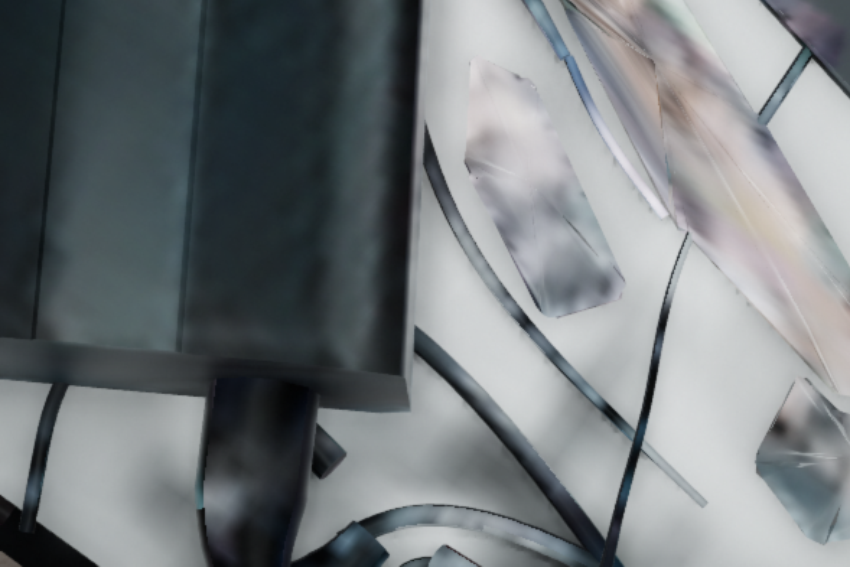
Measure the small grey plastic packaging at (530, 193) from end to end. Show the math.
Real span ~ 6.8 cm
Edge pixels: (470, 62), (584, 310)
Span in the image = sqrt((584 - 470)**2 + (310 - 62)**2) = 273 px
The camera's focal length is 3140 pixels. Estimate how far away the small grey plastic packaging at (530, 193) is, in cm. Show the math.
Distance = focal length * real span / span in the image = 3140 * 6.8 / 273 = 78.2 cm
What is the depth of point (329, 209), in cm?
71.0
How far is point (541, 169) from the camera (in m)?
0.761
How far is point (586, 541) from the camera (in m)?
0.719
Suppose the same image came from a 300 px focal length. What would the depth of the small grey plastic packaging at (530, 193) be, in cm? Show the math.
Distance = focal length * real span / span in the image = 300 * 6.8 / 273 = 7.5 cm
